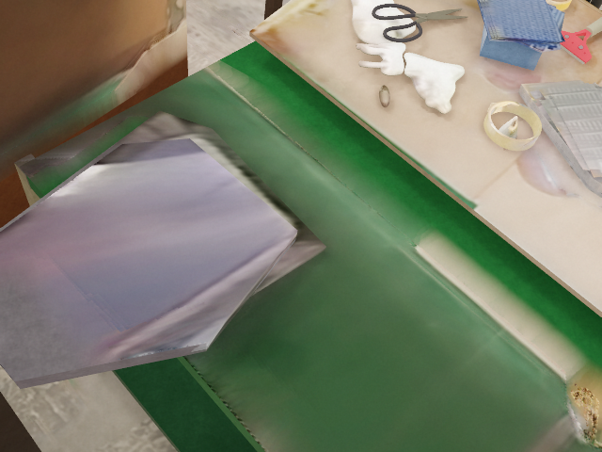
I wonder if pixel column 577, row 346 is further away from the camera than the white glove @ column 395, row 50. Nope
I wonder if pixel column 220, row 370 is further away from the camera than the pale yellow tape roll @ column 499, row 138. Nope
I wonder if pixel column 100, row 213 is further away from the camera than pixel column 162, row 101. Nope
